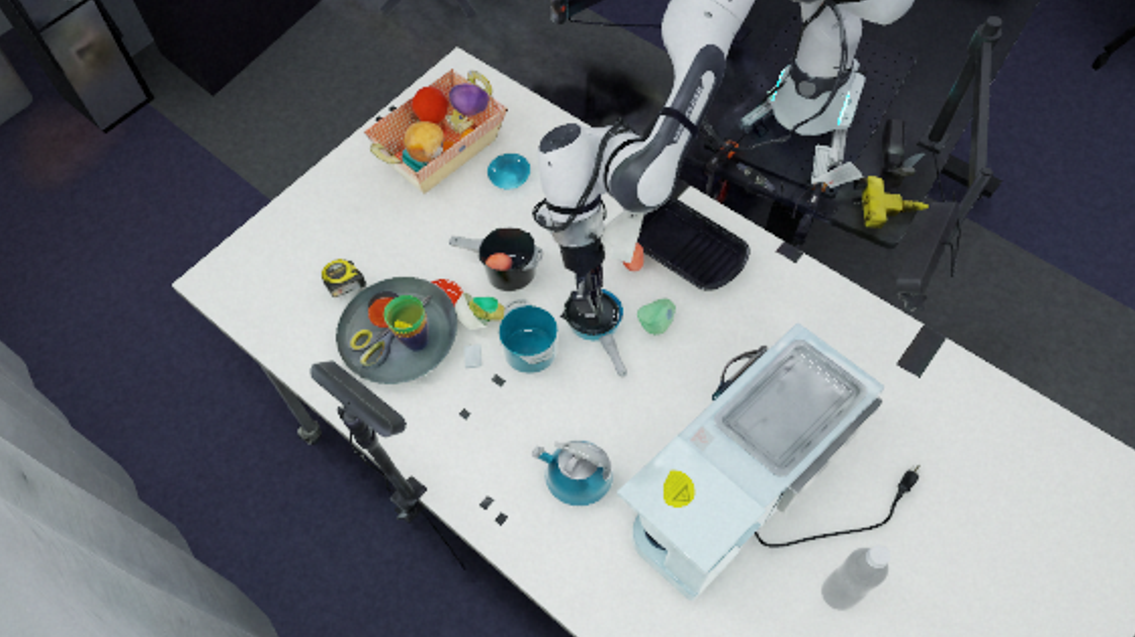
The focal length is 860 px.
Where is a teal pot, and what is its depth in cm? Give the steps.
Location: (537, 328)
Opposite edges: (524, 371), (530, 303)
Span in the image = √((530 − 524)² + (371 − 303)²) = 68 px
Actual span ≈ 13.6 cm
Depth = focal length × actual span ÷ span in the image = 860 × 13.6 ÷ 68 = 172.0 cm
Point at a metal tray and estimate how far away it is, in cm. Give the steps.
Location: (771, 409)
Opposite edges: (758, 373), (824, 438)
Span in the image = √((824 − 758)² + (438 − 373)²) = 93 px
Actual span ≈ 14.9 cm
Depth = focal length × actual span ÷ span in the image = 860 × 14.9 ÷ 93 = 137.8 cm
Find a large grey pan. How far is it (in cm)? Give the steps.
Location: (438, 344)
Opposite edges: (335, 330), (456, 330)
Span in the image = 456 − 335 = 121 px
Actual span ≈ 24.8 cm
Depth = focal length × actual span ÷ span in the image = 860 × 24.8 ÷ 121 = 176.3 cm
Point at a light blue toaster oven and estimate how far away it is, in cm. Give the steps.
Location: (719, 508)
Opposite edges: (644, 560), (836, 349)
Span in the image = √((836 − 644)² + (560 − 349)²) = 285 px
Actual span ≈ 48.0 cm
Depth = focal length × actual span ÷ span in the image = 860 × 48.0 ÷ 285 = 144.8 cm
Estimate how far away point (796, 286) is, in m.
1.745
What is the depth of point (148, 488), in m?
2.517
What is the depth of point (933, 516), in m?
1.513
